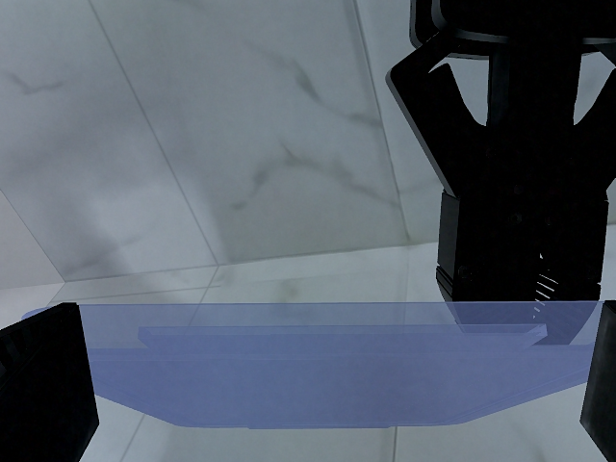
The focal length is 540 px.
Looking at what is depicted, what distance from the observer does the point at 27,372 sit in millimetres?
78

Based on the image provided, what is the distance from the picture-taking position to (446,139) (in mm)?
190

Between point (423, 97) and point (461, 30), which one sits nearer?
point (461, 30)

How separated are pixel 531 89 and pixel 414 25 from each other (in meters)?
0.052

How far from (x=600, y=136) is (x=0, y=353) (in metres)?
0.190

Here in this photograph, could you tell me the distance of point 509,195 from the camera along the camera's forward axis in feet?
0.614

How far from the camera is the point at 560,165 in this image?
0.609 feet

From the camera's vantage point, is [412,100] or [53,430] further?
[412,100]

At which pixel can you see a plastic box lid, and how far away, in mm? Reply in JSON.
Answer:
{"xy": [386, 350], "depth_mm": 111}

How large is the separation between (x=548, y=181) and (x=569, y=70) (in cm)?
3.7

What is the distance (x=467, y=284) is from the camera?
193 millimetres

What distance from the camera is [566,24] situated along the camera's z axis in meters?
0.164

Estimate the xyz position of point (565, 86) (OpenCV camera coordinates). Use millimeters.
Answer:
(86, -48, 181)

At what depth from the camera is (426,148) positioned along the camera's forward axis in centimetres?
19.5

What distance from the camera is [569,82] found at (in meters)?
0.181

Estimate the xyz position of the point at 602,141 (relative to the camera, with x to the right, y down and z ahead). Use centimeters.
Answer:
(10.3, -3.1, 19.0)

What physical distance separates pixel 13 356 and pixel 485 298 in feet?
0.520

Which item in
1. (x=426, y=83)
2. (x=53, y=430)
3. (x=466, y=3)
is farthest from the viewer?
(x=426, y=83)
